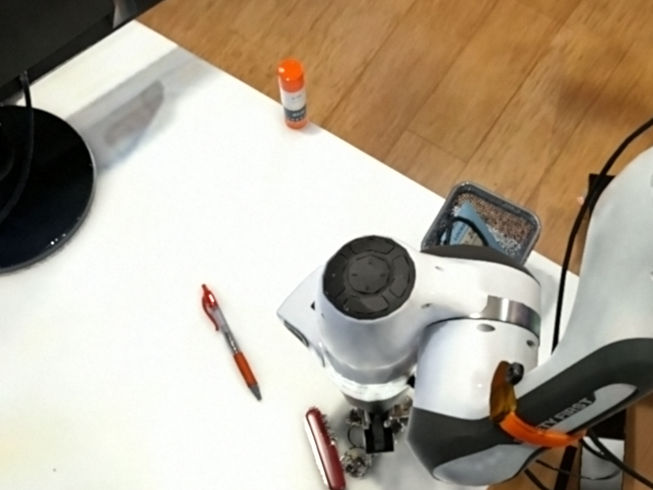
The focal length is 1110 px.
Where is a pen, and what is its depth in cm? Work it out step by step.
Location: (255, 388)
Edges: (199, 283), (257, 401)
Size in pixels = √((257 - 199)² + (401 - 283)²) = 131 px
Actual size ≈ 14.6 cm
Depth = focal length × actual size / size in pixels = 1110 × 14.6 / 131 = 123.7 cm
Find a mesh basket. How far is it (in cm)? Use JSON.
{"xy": [474, 186], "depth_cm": 111.1}
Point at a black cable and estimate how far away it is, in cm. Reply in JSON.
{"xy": [24, 170], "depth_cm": 117.4}
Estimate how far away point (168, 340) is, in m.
1.165
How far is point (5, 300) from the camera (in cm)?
117.0
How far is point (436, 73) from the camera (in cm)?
216.0
